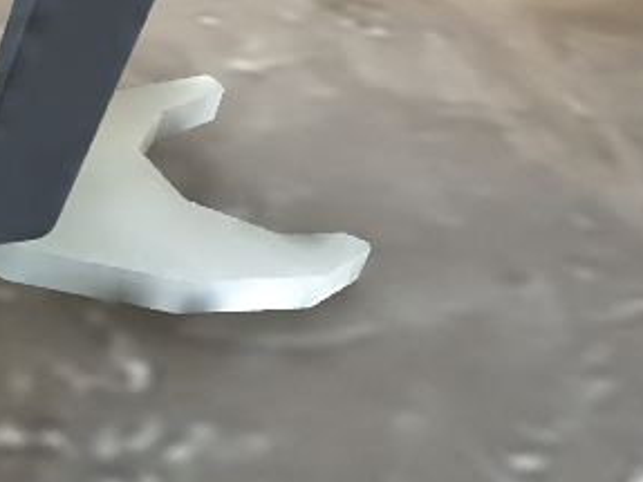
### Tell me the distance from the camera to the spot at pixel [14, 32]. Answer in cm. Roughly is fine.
Roughly 11 centimetres.

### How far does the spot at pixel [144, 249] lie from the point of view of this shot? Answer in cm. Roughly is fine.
Roughly 15 centimetres.

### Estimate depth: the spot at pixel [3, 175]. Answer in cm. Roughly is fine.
Roughly 12 centimetres.

